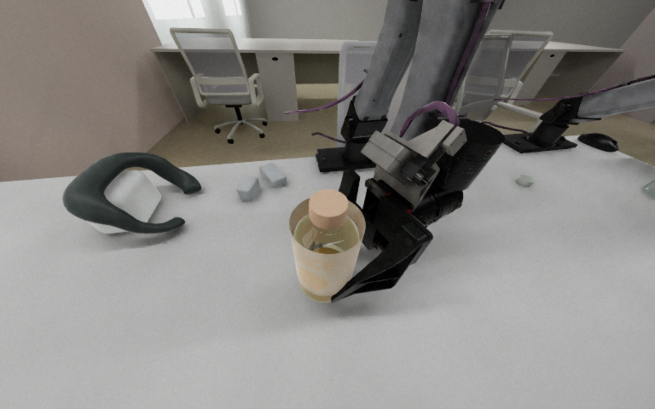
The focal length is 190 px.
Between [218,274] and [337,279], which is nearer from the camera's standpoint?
[337,279]

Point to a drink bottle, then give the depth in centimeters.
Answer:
[321, 261], 15.3 centimeters

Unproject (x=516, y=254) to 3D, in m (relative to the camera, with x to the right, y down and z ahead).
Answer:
(0.334, 0.088, 0.338)

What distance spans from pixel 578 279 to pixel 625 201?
1.124ft

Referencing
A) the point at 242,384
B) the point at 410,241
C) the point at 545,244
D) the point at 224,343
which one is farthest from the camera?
the point at 545,244

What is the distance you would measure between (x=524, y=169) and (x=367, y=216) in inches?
23.00

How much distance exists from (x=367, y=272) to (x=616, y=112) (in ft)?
2.44

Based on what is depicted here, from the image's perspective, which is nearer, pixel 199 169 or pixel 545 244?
pixel 545 244

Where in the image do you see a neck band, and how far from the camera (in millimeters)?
[115, 207], 283 millimeters

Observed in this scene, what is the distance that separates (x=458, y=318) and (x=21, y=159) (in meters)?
2.14

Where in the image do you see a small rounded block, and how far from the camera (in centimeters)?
(269, 173), 44.8 centimeters

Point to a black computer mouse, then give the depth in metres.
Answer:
(599,139), 0.617 metres

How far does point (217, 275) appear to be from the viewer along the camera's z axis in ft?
0.98

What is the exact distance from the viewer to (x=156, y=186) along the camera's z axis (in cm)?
44.4

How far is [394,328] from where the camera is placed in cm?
25.4

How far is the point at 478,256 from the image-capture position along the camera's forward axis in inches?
13.15

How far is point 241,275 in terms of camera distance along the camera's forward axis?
300mm

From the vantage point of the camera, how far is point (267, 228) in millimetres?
365

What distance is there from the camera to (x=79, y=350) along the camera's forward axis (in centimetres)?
23.0

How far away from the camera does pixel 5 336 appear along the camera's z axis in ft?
0.78

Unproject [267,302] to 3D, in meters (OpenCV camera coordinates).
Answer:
(-0.086, 0.139, 0.273)
